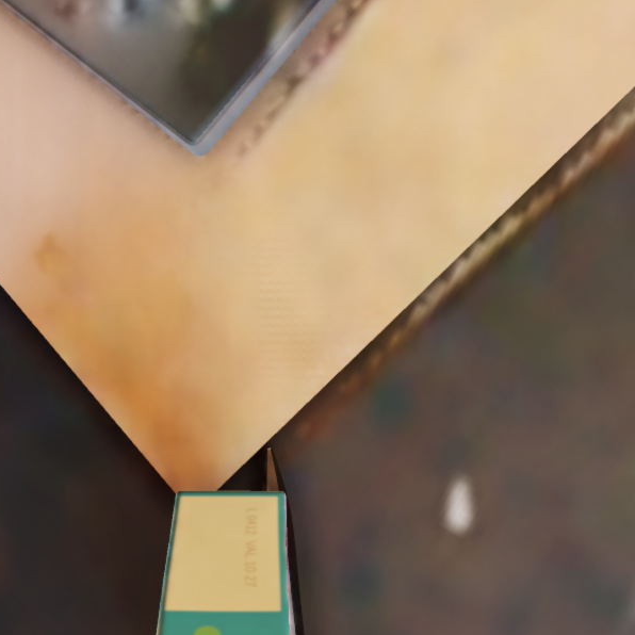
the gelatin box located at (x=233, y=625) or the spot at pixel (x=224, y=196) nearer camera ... the gelatin box located at (x=233, y=625)
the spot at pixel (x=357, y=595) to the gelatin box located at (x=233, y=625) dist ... 0.087m
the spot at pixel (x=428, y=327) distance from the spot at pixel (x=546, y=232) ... 0.041m
